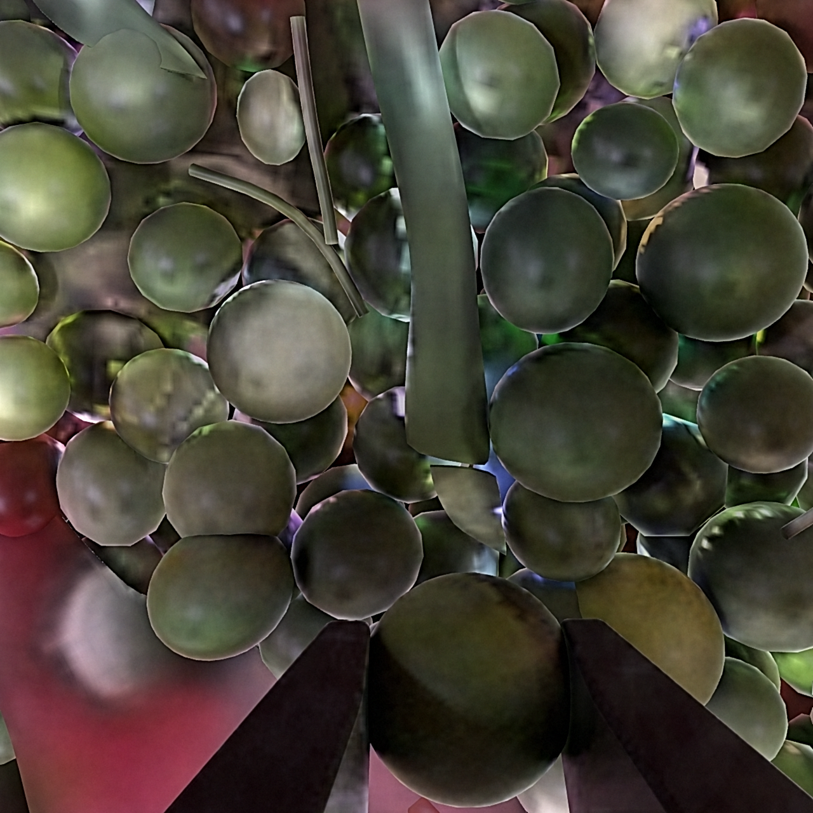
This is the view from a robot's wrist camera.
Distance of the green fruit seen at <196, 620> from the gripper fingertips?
about 4.4 cm

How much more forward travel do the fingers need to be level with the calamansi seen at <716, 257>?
about 4.2 cm

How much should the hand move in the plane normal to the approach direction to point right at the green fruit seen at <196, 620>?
left: 3.3 cm, then down: 1.3 cm

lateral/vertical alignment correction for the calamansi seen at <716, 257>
right: 3.7 cm, then up: 3.3 cm

